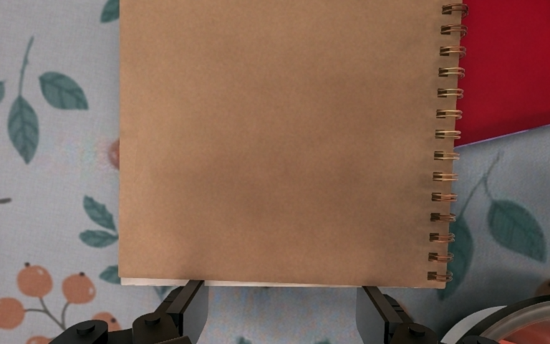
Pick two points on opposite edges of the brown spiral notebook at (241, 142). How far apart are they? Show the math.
Real size ~ 14.6 cm
Edges: (119, 142), (453, 144)
Size in the image = sqrt((453 - 119)**2 + (144 - 142)**2) = 334 px
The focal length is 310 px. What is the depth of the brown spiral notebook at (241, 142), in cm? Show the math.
Distance from the camera = focal length * real size / size in the image = 310 * 14.6 / 334 = 13.6 cm
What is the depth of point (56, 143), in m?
0.18
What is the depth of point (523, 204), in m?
0.18
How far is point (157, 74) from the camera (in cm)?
13.4
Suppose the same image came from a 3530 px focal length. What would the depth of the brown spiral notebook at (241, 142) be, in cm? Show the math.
Distance from the camera = focal length * real size / size in the image = 3530 * 14.6 / 334 = 154.3 cm
